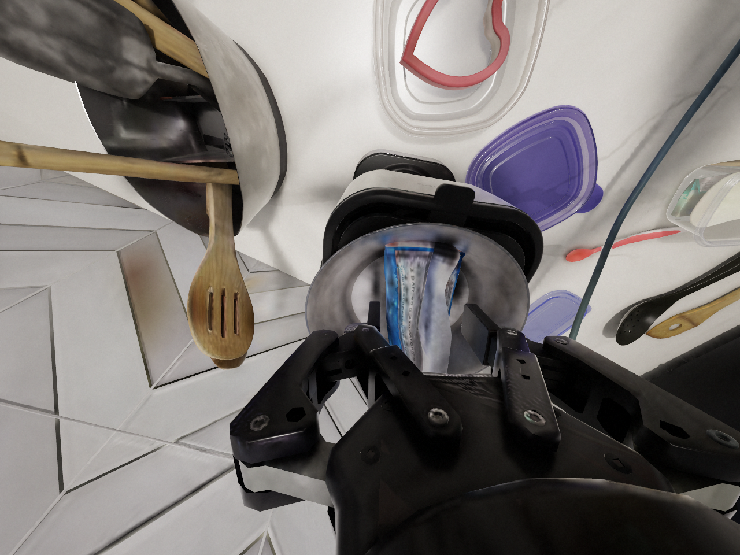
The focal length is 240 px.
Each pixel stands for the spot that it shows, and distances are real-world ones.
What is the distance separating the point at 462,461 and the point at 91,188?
23.31 inches

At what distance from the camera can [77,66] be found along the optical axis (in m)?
0.185

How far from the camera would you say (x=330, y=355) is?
10.9 cm

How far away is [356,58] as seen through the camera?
0.295 m

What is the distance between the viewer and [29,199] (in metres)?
0.319

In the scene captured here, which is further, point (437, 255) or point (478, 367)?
point (478, 367)

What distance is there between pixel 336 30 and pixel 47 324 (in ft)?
1.416

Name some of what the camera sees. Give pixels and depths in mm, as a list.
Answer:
- clear container (716, 180): 314 mm
- slotted wooden spoon (221, 259): 241 mm
- blue packet (429, 336): 142 mm
- wooden utensil (61, 156): 195 mm

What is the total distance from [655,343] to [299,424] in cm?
80.6

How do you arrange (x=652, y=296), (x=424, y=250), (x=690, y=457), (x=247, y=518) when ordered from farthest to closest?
(x=652, y=296) → (x=247, y=518) → (x=424, y=250) → (x=690, y=457)

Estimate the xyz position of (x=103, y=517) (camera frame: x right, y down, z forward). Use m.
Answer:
(-0.191, 0.173, 0.176)

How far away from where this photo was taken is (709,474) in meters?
0.062

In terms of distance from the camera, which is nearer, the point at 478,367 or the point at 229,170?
the point at 478,367

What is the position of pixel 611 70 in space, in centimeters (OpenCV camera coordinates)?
(28.9, -24.8, 29.3)

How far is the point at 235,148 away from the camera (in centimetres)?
21.5

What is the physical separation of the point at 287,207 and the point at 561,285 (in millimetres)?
515

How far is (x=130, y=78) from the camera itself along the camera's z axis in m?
0.204

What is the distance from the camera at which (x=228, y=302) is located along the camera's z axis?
0.744 feet
